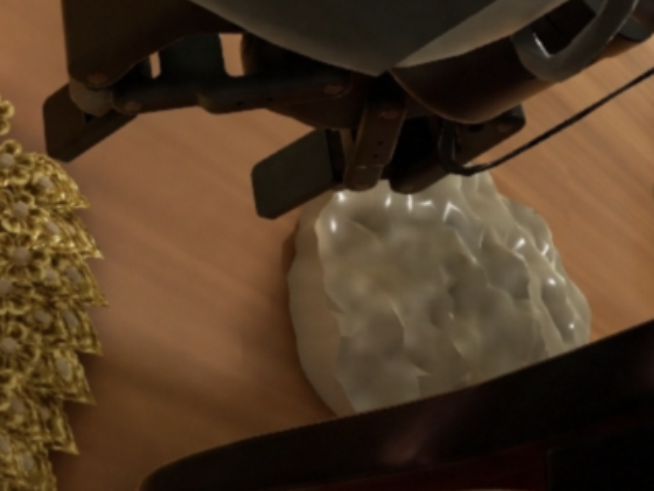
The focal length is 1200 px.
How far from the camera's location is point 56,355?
0.436 metres

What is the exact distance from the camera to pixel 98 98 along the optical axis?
1.147ft

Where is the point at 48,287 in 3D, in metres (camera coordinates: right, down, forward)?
(-0.103, 0.016, 0.443)

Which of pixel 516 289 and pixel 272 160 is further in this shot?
pixel 516 289

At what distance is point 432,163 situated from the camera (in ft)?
1.368

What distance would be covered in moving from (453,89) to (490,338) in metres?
0.305

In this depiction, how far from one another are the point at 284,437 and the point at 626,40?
16.7 cm

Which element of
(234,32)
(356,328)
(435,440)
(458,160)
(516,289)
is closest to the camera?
(234,32)

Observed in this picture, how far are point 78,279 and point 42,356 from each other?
39 millimetres

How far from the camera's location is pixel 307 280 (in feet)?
1.831

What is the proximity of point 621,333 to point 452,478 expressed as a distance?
0.243 ft

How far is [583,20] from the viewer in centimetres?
29.7

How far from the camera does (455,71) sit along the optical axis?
316 mm

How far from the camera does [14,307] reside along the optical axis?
41.6cm

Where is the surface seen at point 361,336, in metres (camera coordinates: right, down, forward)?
(0.016, 0.042, 0.549)

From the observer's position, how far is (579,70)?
0.617ft

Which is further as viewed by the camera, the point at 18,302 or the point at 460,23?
the point at 18,302

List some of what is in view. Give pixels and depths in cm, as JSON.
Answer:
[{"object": "ornate gold jewelry", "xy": [25, 348], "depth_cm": 41.5}]
